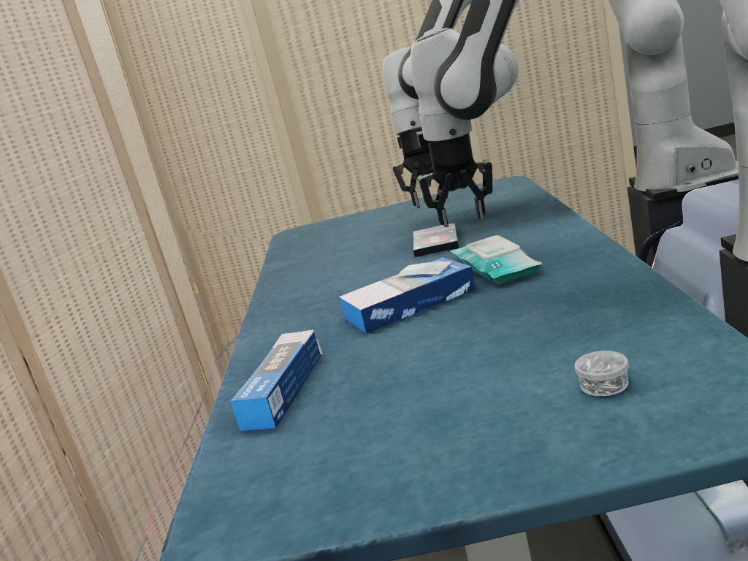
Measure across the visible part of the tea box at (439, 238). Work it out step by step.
Physical span ≈ 9.4 cm
Opposite edges: (413, 244), (457, 235)
Span in the image = √((457 − 413)² + (244 − 235)²) = 45 px
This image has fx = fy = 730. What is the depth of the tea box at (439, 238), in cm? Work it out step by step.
Depth = focal length × physical span ÷ span in the image = 730 × 9.4 ÷ 45 = 152.5 cm
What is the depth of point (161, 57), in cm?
220.0
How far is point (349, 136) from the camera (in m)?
2.29
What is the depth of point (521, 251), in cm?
132.4
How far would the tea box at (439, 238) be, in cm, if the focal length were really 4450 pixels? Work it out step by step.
Depth = focal length × physical span ÷ span in the image = 4450 × 9.4 ÷ 45 = 929.6 cm
